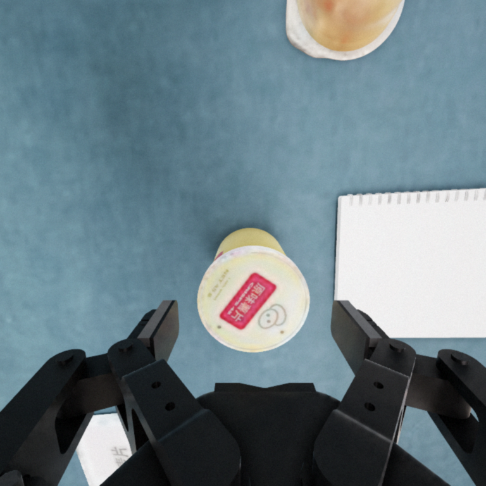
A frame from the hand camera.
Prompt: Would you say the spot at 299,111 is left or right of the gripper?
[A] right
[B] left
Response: A

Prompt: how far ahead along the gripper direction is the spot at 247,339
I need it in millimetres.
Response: 12 mm

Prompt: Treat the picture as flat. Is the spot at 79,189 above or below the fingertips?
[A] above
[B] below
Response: A

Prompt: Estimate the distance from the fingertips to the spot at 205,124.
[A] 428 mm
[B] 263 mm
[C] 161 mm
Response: C

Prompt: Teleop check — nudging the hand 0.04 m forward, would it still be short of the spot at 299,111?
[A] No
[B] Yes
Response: B

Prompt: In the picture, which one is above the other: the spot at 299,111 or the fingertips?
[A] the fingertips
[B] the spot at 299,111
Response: B

